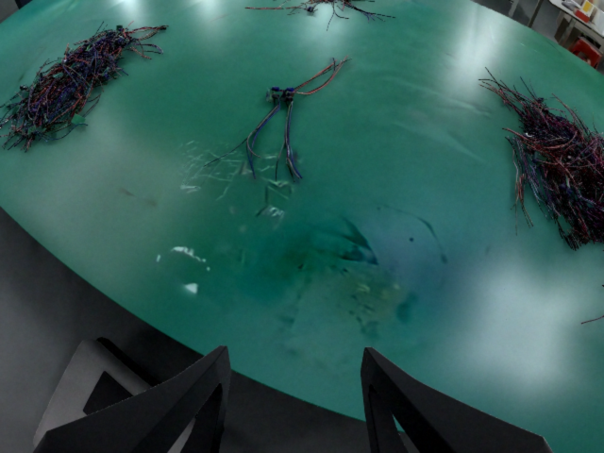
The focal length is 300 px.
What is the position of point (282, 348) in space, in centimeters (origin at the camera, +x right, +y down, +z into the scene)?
(-1.7, 10.7, 24.9)

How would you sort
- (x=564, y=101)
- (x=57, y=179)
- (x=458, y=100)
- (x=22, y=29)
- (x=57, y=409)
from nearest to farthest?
1. (x=57, y=179)
2. (x=458, y=100)
3. (x=564, y=101)
4. (x=57, y=409)
5. (x=22, y=29)

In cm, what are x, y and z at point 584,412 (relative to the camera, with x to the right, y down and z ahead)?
(33.7, 22.2, 19.6)

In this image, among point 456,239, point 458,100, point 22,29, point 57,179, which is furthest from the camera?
point 22,29

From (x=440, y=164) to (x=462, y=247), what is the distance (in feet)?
0.377

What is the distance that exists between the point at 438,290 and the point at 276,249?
166mm

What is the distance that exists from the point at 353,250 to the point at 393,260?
0.041m

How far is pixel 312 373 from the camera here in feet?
0.785

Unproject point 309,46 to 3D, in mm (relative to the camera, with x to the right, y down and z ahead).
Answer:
(13, -322, 476)

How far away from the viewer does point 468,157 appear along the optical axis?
0.360 m

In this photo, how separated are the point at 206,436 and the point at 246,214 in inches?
9.75

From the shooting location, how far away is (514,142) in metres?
0.383

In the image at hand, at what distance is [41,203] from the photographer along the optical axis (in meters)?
0.315

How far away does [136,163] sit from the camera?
34.4cm

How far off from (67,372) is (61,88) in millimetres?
745

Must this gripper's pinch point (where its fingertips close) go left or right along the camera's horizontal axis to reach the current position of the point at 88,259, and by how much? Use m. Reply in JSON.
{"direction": "left", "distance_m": 0.239}

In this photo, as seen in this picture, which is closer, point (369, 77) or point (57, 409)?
point (369, 77)

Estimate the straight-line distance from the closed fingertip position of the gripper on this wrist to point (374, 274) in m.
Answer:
0.191

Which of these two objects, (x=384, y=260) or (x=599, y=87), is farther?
(x=599, y=87)

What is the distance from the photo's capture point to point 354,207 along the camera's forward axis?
318 mm

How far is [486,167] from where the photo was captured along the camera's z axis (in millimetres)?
353

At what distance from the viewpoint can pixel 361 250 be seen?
295 mm

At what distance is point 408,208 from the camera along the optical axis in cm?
31.9

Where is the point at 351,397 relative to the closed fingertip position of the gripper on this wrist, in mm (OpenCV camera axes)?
(45, 96, 122)

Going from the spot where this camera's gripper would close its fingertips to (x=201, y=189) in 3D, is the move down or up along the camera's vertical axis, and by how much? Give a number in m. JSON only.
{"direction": "up", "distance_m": 0.093}

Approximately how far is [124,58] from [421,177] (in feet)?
1.968

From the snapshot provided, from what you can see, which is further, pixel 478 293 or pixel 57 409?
pixel 57 409
